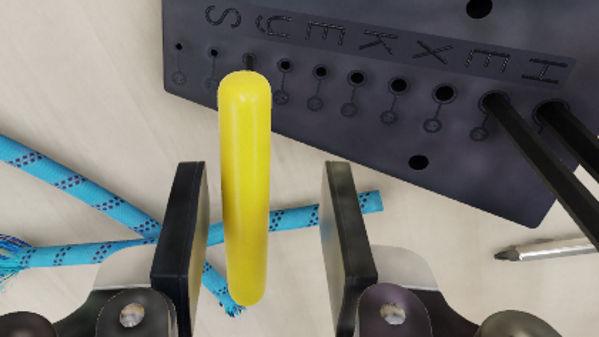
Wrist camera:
**I want to know the distance between the gripper fingertips and the large yellow hex key @ (594, 157).**
Approximately 12.1 cm.

**How far left or right of the fingertips is the blue rope @ (77, 254)?**
11.3 cm left.

**Ignoring left-right and up-down, how far ahead of the fingers along the gripper's pointing direction is the blue rope @ (77, 254)?**
Approximately 8.3 cm.

**I need to line up with the orange screwdriver. How far sideways?**
19.9 cm right.

**If the end effector travels 6 cm straight along where it's pointed, does it stop short of the orange screwdriver? Yes or no?**
Yes.

